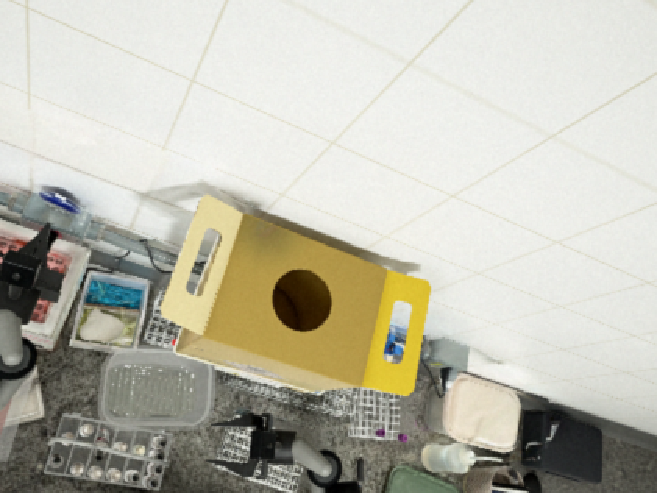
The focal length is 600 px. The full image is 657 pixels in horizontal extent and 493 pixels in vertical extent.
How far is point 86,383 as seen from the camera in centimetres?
119.0

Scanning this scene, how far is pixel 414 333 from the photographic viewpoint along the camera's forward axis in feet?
2.699

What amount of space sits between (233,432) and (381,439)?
14.57 inches

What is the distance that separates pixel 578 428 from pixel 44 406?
1.266 metres

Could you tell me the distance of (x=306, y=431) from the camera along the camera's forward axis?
134.5 cm

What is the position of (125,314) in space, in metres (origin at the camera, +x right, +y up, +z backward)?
(-0.412, -0.138, -1.232)

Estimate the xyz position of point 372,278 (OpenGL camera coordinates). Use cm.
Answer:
(6.1, -4.5, -84.5)

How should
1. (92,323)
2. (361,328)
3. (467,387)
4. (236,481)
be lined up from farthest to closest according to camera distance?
(467,387), (236,481), (92,323), (361,328)

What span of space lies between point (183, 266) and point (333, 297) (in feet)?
0.679

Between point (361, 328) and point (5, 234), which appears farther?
point (5, 234)

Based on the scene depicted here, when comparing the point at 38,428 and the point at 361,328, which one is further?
the point at 38,428

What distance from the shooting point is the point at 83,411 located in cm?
117.4

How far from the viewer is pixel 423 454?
4.702ft

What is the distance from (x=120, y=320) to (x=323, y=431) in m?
0.507

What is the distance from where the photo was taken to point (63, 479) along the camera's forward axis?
3.704 ft

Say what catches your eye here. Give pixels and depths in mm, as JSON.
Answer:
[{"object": "beige basket", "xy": [509, 475], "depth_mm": 1435}, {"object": "black box", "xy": [543, 437], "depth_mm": 1513}, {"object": "cream bin lid", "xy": [484, 401], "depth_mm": 1391}]

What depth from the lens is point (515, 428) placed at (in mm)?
1406

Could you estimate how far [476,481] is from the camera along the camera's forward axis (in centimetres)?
142.2
